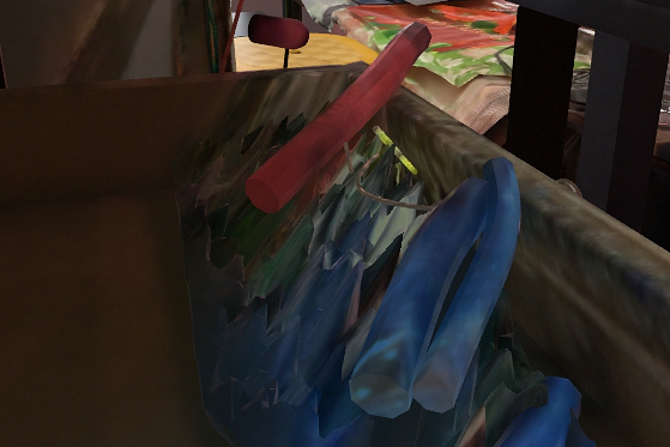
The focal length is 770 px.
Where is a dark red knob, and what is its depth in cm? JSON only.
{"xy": [270, 31], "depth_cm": 31.5}
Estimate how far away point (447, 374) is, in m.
0.144
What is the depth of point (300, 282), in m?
0.217
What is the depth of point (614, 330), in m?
0.171
